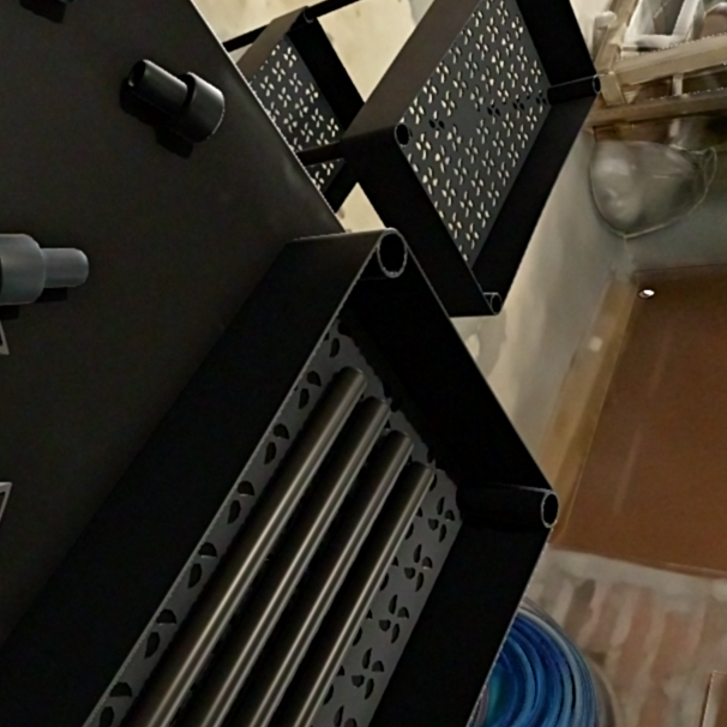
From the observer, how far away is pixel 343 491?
0.338 metres

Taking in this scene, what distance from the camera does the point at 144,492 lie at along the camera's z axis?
26.2 cm

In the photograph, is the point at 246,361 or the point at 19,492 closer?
the point at 19,492

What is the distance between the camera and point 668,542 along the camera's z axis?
1.903 metres

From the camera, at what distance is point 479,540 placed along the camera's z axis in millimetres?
420

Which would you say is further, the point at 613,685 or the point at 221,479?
the point at 613,685

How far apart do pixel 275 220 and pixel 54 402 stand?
0.392 feet

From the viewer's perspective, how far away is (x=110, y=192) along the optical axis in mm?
268

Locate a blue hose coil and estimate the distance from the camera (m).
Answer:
(532, 671), 1.674 m

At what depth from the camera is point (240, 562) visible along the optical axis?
298mm

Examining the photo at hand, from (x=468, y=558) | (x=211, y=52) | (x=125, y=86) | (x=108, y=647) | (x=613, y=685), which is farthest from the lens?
(x=613, y=685)

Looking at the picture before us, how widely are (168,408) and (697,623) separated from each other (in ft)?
5.309

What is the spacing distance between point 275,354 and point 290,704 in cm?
14.9

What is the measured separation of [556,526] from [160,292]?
1.890m

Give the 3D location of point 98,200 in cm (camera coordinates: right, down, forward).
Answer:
(-8.8, -5.4, 26.4)

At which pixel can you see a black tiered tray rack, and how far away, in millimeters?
(546, 13), 795 millimeters

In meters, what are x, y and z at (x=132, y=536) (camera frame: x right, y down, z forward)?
(-0.073, 0.055, 0.250)

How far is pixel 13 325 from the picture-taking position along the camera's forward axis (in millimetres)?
242

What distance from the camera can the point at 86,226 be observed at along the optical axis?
0.856ft
